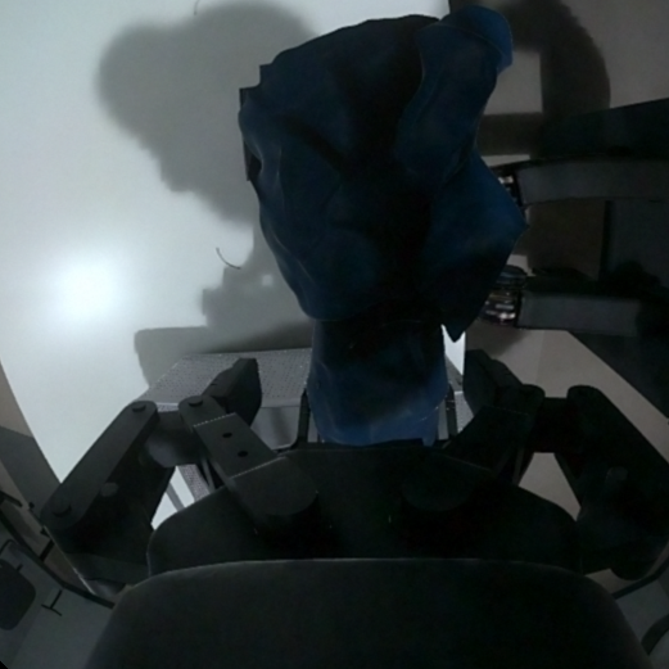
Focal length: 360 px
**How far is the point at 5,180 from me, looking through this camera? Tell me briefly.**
Roughly 14.2 inches.

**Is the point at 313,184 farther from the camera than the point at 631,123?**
nope

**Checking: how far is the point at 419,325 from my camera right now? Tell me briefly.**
About 6.2 inches.

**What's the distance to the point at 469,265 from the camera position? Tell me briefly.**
I'd estimate 5.0 inches.

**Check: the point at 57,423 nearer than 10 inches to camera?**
nope

